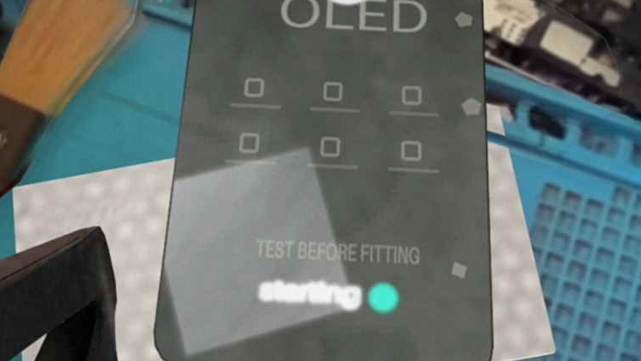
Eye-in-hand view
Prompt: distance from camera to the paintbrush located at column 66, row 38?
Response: 10.0 inches

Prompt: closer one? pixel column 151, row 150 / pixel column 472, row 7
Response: pixel column 472, row 7

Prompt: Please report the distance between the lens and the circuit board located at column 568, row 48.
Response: 9.6 inches

